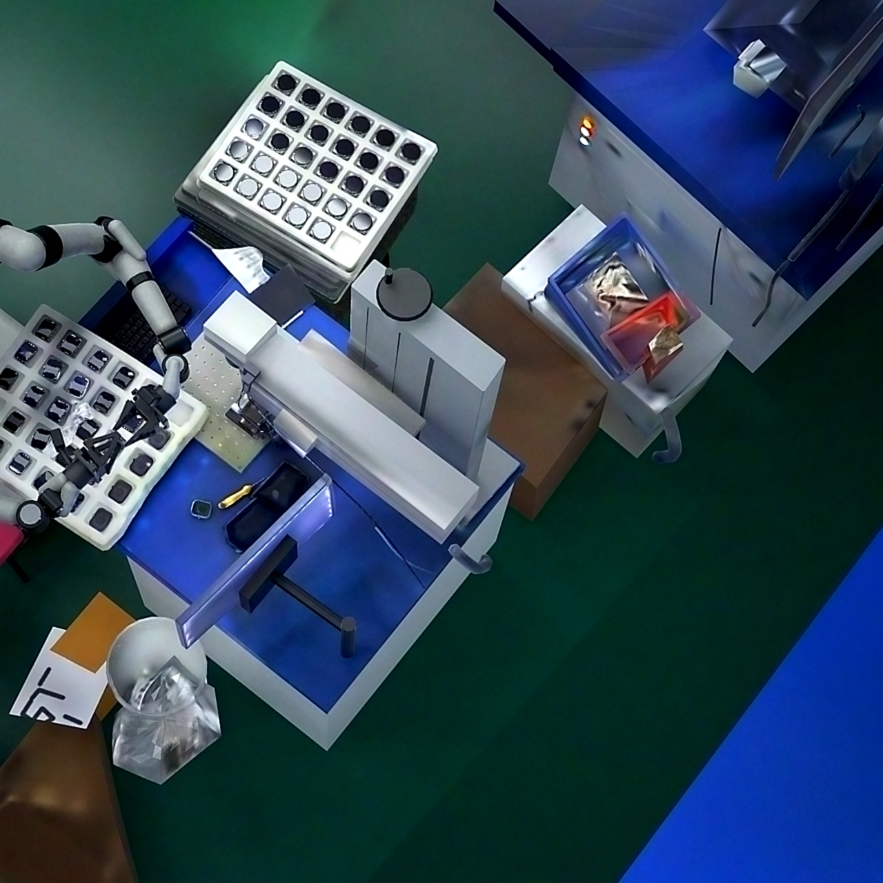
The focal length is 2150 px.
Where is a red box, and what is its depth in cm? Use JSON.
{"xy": [648, 330], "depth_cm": 531.3}
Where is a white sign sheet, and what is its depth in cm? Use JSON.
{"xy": [72, 683], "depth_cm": 502.1}
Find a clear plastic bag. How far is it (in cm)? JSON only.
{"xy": [186, 737], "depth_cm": 485.6}
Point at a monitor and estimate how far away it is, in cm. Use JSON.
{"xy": [268, 554], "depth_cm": 454.4}
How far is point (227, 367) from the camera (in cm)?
491.9
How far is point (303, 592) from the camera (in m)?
4.54
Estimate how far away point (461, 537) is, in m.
4.84
